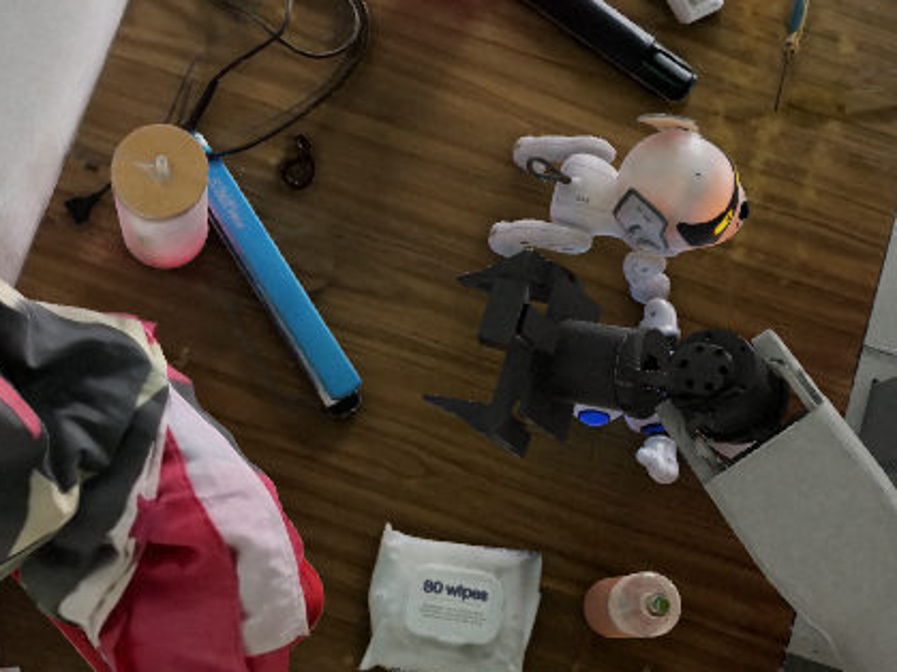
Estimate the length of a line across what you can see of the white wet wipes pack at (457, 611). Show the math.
Physical span ≈ 13.6 cm
Opposite edges: (368, 594), (533, 627)
Span in pixels = √((533 - 368)² + (627 - 594)²) = 168 px
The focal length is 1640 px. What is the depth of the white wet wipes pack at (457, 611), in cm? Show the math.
Depth = focal length · physical span / span in pixels = 1640 · 13.6 / 168 = 132.8 cm
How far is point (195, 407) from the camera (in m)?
1.283
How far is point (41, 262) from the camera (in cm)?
140.4
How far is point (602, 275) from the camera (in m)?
1.429
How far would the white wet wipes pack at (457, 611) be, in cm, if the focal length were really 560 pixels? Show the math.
Depth = focal length · physical span / span in pixels = 560 · 13.6 / 168 = 45.3 cm
